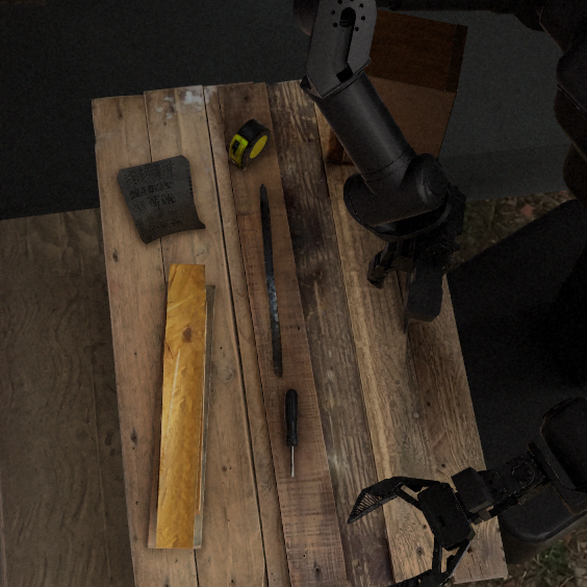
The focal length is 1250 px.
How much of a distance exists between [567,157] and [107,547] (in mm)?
1335

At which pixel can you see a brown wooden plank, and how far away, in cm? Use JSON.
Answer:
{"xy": [304, 502], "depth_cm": 182.2}

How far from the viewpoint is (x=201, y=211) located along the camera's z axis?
79.88 inches

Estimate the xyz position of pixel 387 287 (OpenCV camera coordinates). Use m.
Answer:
(0.148, -0.009, 1.977)

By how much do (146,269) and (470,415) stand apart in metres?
0.556

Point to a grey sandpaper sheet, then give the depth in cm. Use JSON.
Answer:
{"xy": [153, 198], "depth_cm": 203.2}

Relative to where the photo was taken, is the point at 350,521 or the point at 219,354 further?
the point at 219,354

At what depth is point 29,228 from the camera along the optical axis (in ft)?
9.442

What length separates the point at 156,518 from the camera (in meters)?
1.809

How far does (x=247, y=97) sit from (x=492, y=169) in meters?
1.075

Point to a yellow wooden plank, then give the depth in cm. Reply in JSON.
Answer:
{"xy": [190, 288], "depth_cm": 191.0}

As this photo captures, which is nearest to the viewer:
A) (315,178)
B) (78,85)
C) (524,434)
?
(315,178)

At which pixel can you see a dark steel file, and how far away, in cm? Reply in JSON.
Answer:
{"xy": [278, 371], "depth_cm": 189.9}

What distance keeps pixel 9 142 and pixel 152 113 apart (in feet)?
2.992

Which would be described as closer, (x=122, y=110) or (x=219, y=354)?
(x=219, y=354)

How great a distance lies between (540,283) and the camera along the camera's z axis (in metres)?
2.685

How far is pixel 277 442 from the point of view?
185.6cm

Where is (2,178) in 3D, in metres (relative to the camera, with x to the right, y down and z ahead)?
(-0.668, -0.264, 2.867)

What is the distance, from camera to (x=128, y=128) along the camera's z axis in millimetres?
2087

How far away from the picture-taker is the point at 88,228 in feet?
9.449

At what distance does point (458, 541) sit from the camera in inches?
63.15
